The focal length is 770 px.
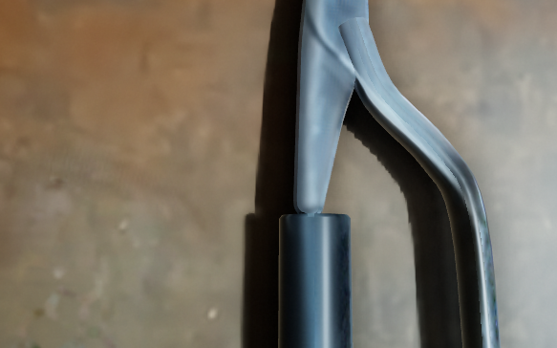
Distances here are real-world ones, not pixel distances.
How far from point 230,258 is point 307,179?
21 mm

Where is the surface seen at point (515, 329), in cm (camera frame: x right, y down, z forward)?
(3.7, 2.4, 12.0)

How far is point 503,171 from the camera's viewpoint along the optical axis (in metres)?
0.122

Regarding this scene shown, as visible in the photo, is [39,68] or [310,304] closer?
[310,304]

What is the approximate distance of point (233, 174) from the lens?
0.125 metres

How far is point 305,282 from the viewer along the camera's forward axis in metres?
0.108

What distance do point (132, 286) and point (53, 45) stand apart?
0.041 m

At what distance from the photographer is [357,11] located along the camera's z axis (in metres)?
0.116

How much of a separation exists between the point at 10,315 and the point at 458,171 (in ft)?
0.241

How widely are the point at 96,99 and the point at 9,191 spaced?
0.80 inches

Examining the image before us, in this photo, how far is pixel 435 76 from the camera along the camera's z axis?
12.4cm

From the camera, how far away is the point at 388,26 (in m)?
0.125

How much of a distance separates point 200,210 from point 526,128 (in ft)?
0.178

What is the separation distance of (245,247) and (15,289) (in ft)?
0.122

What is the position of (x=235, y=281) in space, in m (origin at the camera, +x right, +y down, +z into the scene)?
(-0.007, 0.017, 0.123)

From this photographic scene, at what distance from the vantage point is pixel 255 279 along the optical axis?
0.123m

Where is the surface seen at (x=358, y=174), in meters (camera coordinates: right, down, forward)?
(0.013, 0.000, 0.123)

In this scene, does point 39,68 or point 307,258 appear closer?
point 307,258

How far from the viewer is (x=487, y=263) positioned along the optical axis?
10.9 cm

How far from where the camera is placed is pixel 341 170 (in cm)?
12.4
